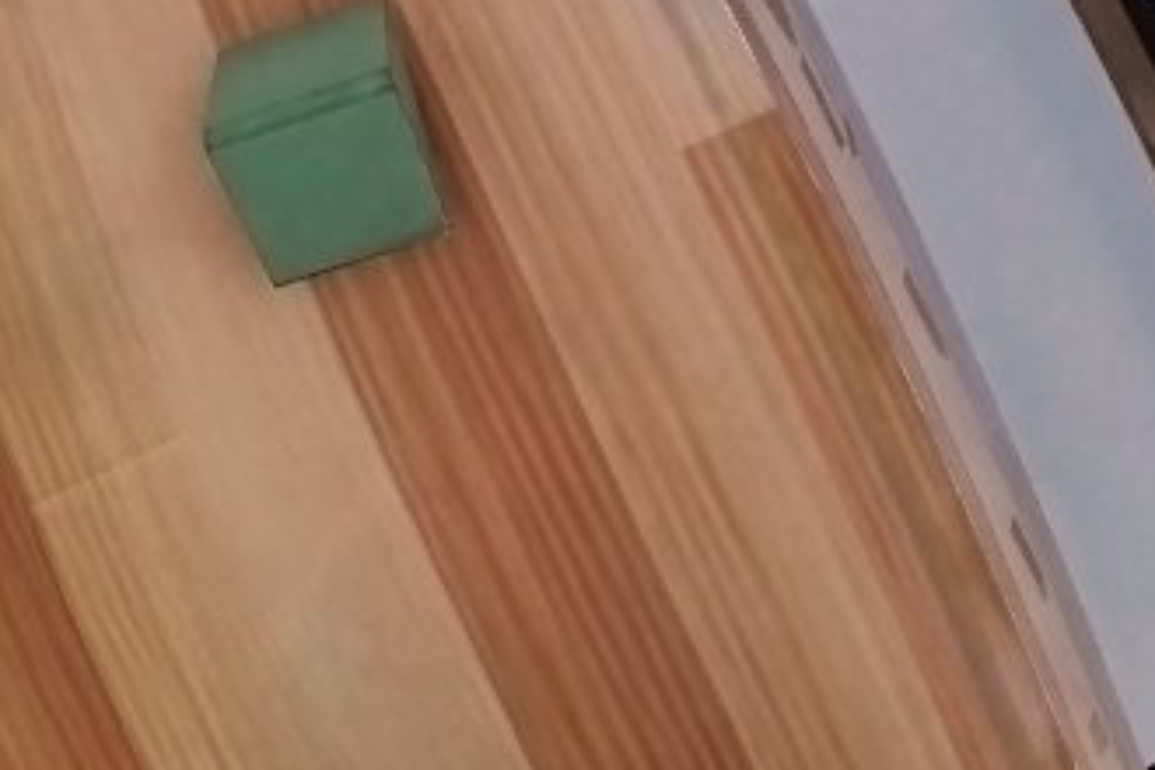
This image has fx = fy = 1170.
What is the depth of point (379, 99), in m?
0.161
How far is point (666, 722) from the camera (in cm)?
17.0
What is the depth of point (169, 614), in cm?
17.2
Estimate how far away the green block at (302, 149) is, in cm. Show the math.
Actual span ≈ 3.1 cm
Opposite edges: (217, 176), (419, 113)
Span in the image = sqrt((419 - 217)^2 + (176 - 113)^2) = 212 px
Distance from the camera = focal length * actual span / span in the image = 1170 * 3.1 / 212 = 17.1 cm
